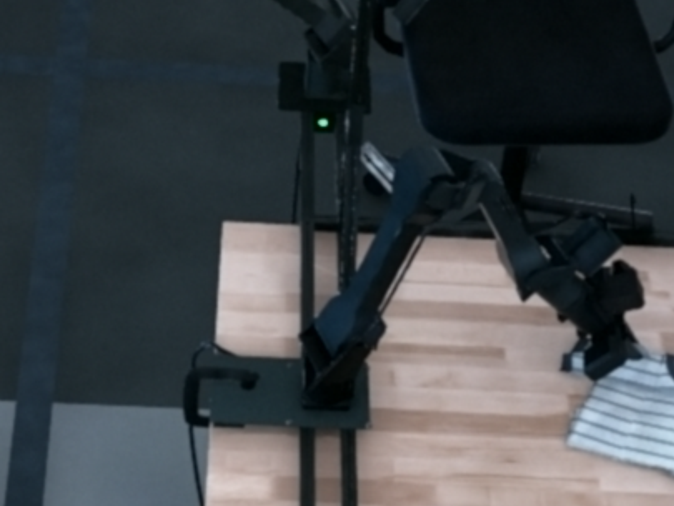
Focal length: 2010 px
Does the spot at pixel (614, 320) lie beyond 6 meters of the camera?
No.

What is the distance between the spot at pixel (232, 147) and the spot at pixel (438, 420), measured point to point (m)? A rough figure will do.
About 1.7 meters.

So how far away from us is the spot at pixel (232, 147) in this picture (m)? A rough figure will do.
About 4.3 meters.

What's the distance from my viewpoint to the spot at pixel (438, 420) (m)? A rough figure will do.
About 2.7 meters.

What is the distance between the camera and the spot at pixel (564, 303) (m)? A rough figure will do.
About 2.7 meters.

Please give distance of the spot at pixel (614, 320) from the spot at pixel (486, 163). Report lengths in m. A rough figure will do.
About 0.3 meters.

